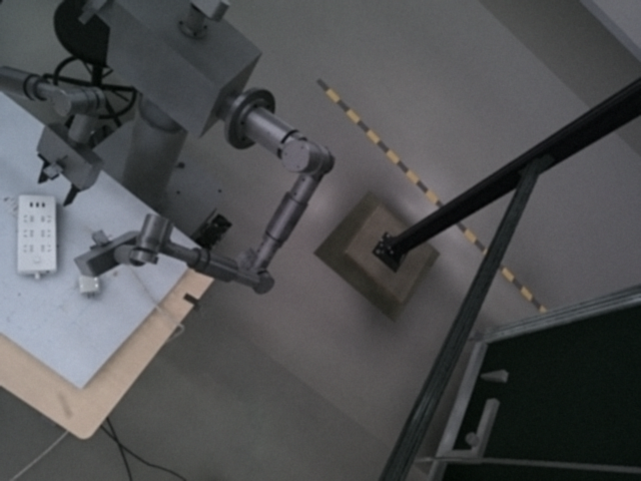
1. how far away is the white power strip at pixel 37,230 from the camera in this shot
127 centimetres
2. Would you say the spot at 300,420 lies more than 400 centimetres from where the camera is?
No
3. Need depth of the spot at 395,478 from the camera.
108 centimetres
